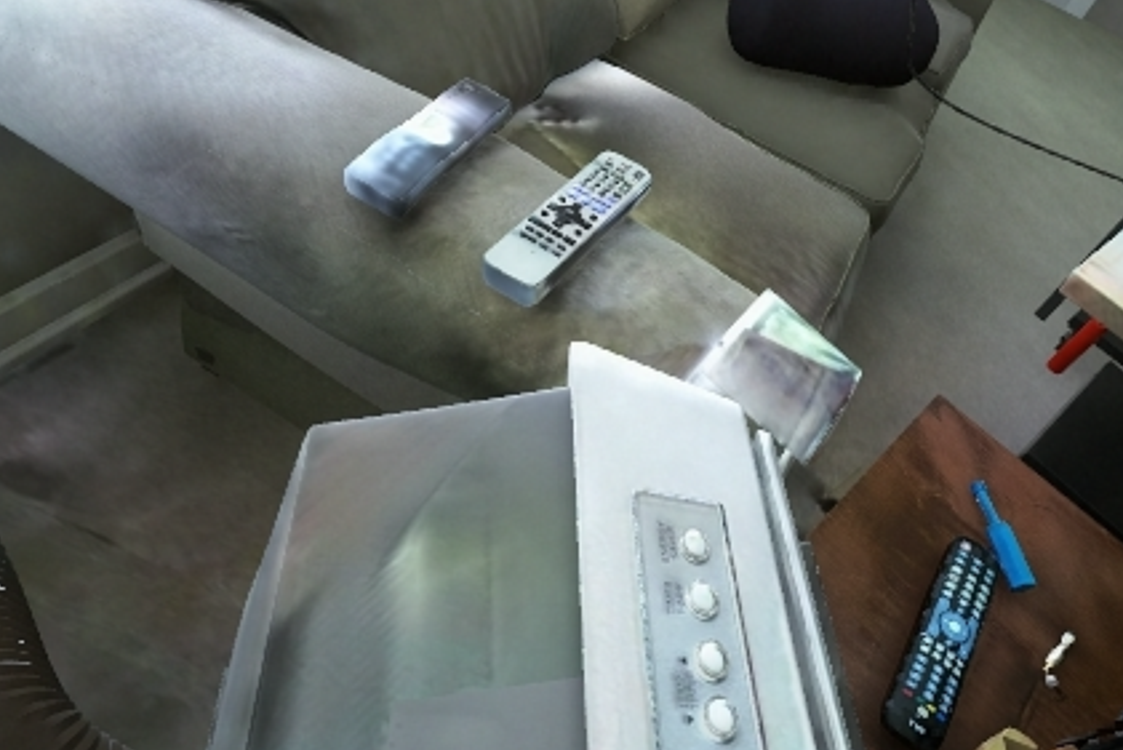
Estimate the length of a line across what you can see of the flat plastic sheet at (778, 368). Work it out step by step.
Actual size ≈ 11.3 cm
Edge pixels: (731, 327), (837, 421)
Size in the image = √((837 − 731)² + (421 − 327)²) = 142 px
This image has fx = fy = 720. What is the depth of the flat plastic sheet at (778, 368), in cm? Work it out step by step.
Depth = focal length × actual size ÷ size in the image = 720 × 11.3 ÷ 142 = 57.3 cm
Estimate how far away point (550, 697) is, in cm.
27.1
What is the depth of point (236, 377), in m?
1.188
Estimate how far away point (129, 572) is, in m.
1.011
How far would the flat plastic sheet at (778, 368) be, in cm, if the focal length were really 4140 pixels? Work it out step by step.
Depth = focal length × actual size ÷ size in the image = 4140 × 11.3 ÷ 142 = 329.5 cm
